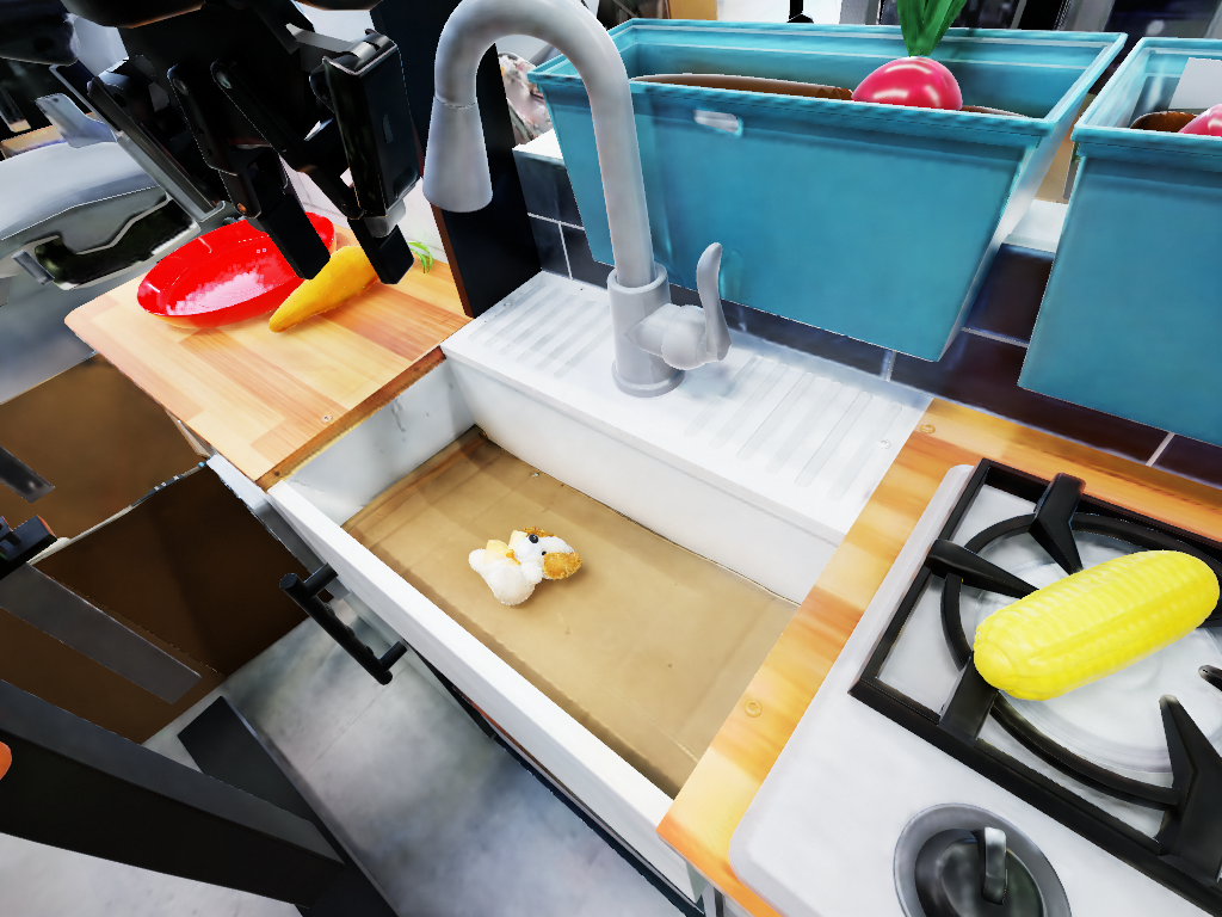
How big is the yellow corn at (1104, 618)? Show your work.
Real size ≈ 8.7 cm
Edge pixels: (979, 672), (1213, 572)
Size in pixels = √((1213 − 979)² + (672 − 572)²) = 254 px
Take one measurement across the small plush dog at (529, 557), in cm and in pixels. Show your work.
Real size ≈ 5.8 cm
Edge pixels: (487, 581), (561, 540)
Size in pixels = √((561 − 487)² + (581 − 540)²) = 85 px
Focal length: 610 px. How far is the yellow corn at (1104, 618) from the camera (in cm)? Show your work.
Depth = focal length × real size / size in pixels = 610 × 8.7 / 254 = 20.9 cm
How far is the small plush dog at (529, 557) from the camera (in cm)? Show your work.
Depth = focal length × real size / size in pixels = 610 × 5.8 / 85 = 41.6 cm
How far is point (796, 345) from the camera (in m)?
0.40
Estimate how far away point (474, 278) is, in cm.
47.2
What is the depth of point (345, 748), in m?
0.85
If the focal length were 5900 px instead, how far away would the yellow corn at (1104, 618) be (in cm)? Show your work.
Depth = focal length × real size / size in pixels = 5900 × 8.7 / 254 = 202.1 cm
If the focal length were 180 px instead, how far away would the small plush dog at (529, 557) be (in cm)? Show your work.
Depth = focal length × real size / size in pixels = 180 × 5.8 / 85 = 12.3 cm
